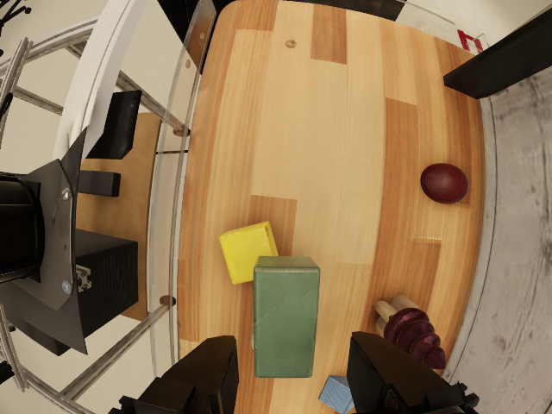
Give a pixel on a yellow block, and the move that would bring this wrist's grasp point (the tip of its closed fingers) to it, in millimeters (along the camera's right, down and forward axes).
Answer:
(238, 253), offset (-27, -33, 50)

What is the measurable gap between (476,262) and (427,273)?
0.06 metres

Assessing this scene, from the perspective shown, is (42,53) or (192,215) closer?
(192,215)

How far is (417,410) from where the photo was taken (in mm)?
36

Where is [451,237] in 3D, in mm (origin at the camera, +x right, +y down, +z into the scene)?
(141, 25, 162)

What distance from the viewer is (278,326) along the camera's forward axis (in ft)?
0.34

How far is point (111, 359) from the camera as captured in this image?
1.097 feet

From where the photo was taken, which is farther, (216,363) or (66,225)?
(66,225)

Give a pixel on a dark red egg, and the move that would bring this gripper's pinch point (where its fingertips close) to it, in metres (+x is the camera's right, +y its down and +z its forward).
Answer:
(455, 188), offset (0.125, -0.072, 0.063)

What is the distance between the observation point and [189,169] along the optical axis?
16.2cm

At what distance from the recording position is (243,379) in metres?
0.16

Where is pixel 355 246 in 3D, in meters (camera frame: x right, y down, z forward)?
(0.055, 0.027, 0.162)

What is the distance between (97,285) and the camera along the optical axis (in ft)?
1.21

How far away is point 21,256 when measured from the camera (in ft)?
0.37

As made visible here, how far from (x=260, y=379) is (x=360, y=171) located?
0.18 metres

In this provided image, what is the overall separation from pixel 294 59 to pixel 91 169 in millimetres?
631

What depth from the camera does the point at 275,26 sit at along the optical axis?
0.16 m

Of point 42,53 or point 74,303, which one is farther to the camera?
point 42,53
